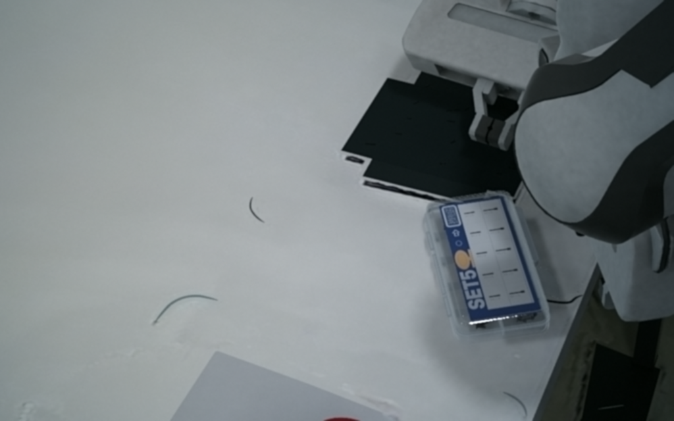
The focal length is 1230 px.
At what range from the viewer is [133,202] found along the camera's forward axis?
3.306 feet

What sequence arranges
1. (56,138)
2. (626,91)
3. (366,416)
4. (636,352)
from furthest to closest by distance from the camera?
(636,352)
(56,138)
(366,416)
(626,91)

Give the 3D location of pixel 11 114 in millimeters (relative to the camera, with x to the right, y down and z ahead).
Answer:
(-290, -86, 1099)

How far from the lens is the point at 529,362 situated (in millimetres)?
866

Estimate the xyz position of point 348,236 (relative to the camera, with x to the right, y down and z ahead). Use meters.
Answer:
(0.009, 0.020, 0.964)

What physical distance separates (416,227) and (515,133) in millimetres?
325

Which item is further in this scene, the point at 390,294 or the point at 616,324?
the point at 616,324

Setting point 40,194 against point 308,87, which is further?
point 308,87

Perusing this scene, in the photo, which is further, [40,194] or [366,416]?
[40,194]

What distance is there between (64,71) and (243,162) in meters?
0.220

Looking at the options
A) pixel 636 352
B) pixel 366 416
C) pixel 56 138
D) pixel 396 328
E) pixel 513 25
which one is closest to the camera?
pixel 366 416

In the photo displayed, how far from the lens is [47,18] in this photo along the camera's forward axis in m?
1.201

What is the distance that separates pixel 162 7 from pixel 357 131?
27.4 cm

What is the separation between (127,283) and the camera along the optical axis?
37.20 inches

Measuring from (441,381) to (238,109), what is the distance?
0.345m

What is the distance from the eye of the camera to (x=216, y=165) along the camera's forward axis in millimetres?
1033

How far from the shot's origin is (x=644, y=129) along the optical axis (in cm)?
56.5

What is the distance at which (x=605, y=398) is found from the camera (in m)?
1.727

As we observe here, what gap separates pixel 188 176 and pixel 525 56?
293 millimetres

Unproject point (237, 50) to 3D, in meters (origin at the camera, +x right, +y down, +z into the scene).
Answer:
(-0.093, -0.148, 1.143)

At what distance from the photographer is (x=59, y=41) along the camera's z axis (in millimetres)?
1172

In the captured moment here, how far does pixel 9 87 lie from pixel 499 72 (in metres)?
0.453

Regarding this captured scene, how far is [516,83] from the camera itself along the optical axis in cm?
97.4
